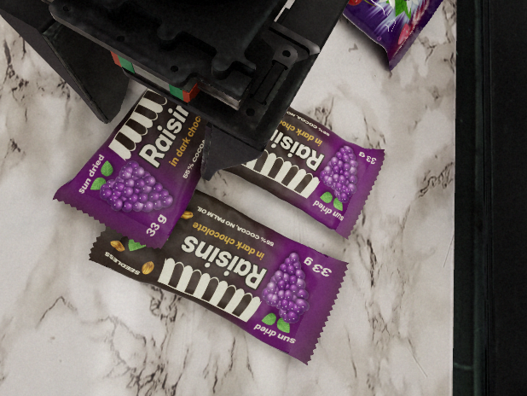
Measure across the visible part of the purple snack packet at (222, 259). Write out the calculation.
True size ≈ 5.5 cm
Edge pixels: (200, 305), (244, 214)
Apparent size = √((244 − 200)² + (305 − 214)²) = 101 px
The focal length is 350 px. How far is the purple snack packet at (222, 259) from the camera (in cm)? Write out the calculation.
Depth = focal length × true size / apparent size = 350 × 5.5 / 101 = 19.1 cm
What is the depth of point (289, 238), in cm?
21.8
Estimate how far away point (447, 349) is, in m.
0.244
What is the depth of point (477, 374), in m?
0.265
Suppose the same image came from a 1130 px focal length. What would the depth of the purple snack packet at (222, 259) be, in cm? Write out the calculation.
Depth = focal length × true size / apparent size = 1130 × 5.5 / 101 = 61.5 cm
